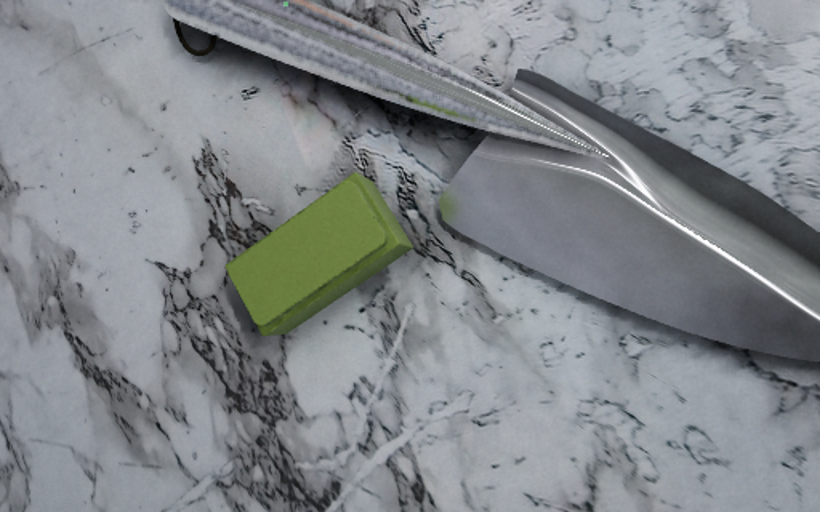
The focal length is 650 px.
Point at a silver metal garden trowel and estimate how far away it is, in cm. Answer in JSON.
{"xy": [550, 146], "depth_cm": 22.5}
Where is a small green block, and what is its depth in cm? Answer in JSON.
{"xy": [306, 266], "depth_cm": 23.3}
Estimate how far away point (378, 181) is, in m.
0.25
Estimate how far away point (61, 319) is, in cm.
29.0
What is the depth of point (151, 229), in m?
0.28
